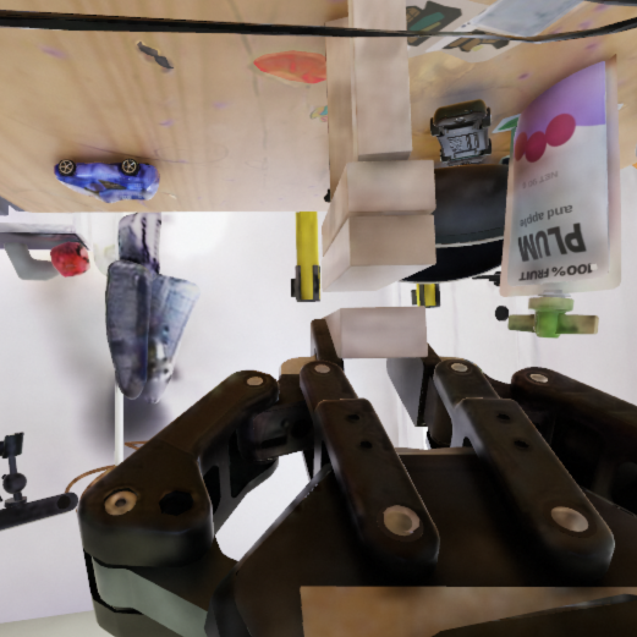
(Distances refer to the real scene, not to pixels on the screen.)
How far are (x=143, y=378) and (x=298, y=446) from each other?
2.024m

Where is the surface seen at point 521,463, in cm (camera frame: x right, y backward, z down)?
(3.5, -8.7, 2.6)

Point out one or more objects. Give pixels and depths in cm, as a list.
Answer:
- short wooden building plank (363, 246): 13.4 cm
- support wooden plank (377, 138): 12.7 cm

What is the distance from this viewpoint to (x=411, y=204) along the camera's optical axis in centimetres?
13.2

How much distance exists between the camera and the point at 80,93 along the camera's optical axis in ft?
0.719

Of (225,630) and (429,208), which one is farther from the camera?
(429,208)

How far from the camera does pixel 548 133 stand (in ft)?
0.814

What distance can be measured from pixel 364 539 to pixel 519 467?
32mm

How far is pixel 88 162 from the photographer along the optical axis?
12.02 inches

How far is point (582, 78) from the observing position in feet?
0.768

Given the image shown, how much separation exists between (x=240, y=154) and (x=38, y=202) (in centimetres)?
21.1

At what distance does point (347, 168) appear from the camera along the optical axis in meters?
0.131

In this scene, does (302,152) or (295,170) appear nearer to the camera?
(302,152)

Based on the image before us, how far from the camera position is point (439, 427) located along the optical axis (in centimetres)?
13.3

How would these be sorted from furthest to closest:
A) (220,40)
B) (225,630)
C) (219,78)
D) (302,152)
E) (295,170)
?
(295,170) → (302,152) → (219,78) → (220,40) → (225,630)

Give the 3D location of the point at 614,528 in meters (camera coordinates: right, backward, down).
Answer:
(0.048, -0.084, 0.035)

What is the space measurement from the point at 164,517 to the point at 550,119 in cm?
26.0

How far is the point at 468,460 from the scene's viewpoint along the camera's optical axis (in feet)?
0.323
